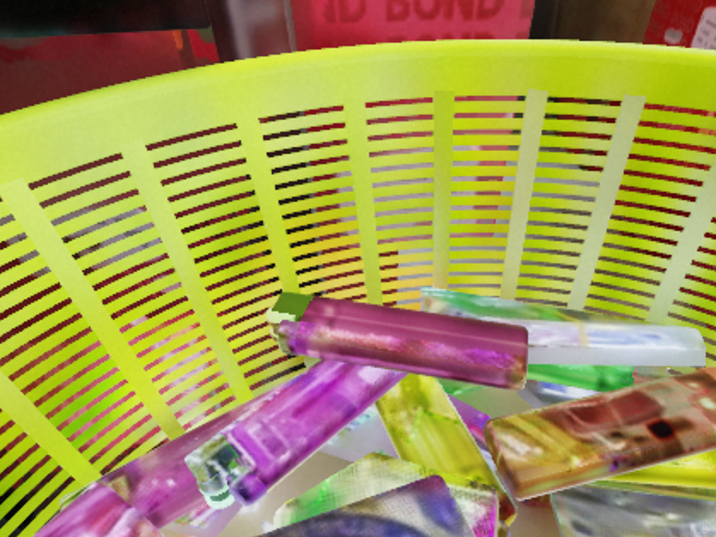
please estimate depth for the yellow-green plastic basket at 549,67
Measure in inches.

5.9

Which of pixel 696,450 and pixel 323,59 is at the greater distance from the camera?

pixel 323,59

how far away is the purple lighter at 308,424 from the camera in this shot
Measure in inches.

5.1

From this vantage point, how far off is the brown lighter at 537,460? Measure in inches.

4.5

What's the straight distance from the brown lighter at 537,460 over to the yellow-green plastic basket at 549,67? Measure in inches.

4.4

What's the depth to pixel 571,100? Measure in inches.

42.9

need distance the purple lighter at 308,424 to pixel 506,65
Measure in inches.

4.7

